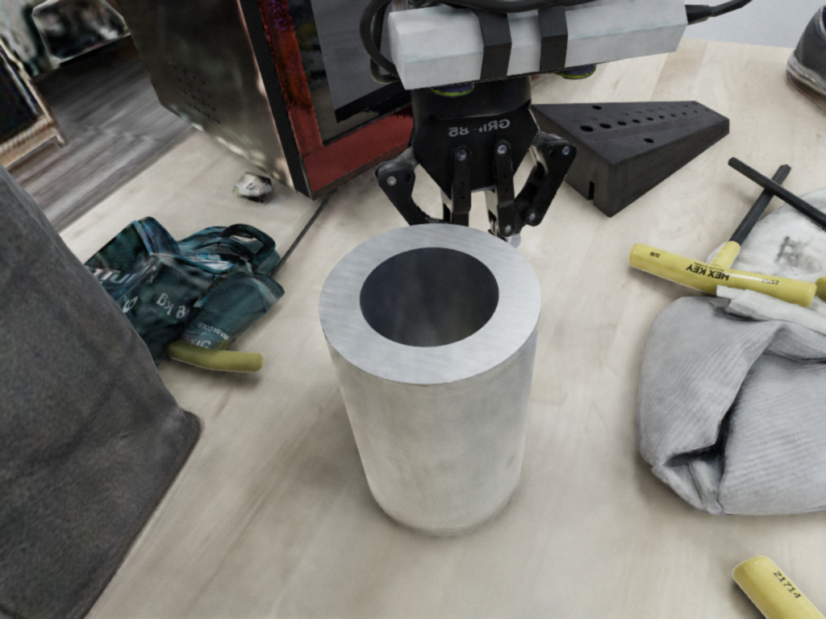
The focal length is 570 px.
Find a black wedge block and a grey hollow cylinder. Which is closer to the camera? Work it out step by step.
Black wedge block: pixel (607, 144), depth ≈ 52.3 cm
Grey hollow cylinder: pixel (403, 363), depth ≈ 23.3 cm
Depths: 23.3 < 52.3
Closer to the camera: grey hollow cylinder
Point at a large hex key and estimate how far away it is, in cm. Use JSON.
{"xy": [778, 192], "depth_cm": 49.2}
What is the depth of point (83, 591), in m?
0.32
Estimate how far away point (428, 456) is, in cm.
26.8
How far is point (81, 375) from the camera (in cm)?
29.7
